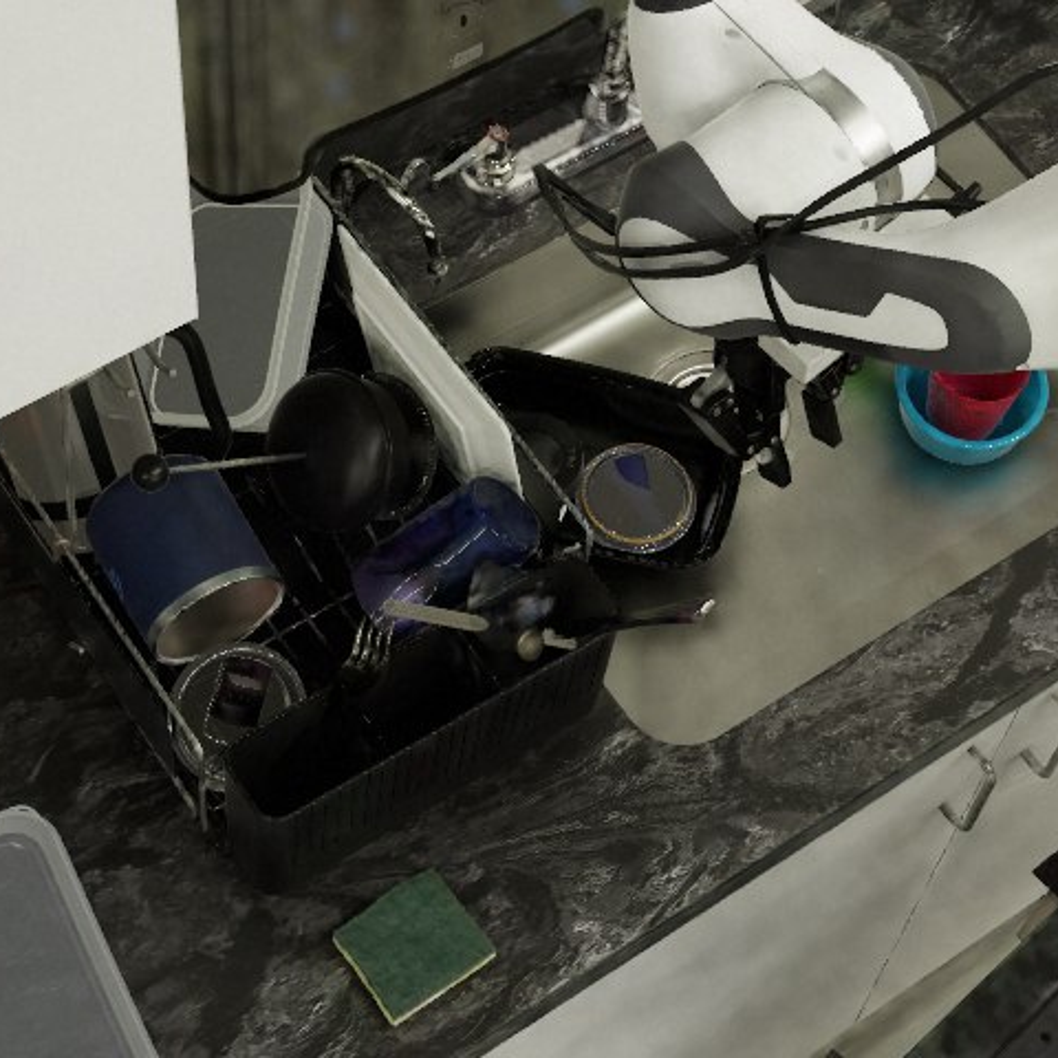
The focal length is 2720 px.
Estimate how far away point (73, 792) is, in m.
1.753
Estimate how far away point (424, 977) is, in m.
1.699
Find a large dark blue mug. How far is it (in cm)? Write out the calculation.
Location: (175, 578)
Endpoints: (117, 594), (246, 520)
Apparent size = sqrt((246 - 117)^2 + (594 - 520)^2) = 149 px
Physical size ≈ 8.9 cm
Depth = focal length * physical size / apparent size = 2720 * 8.9 / 149 = 162.5 cm
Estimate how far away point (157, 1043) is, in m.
1.678
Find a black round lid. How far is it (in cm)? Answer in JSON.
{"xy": [344, 479], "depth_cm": 166.9}
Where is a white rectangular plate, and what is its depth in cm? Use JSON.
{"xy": [461, 426], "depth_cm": 166.9}
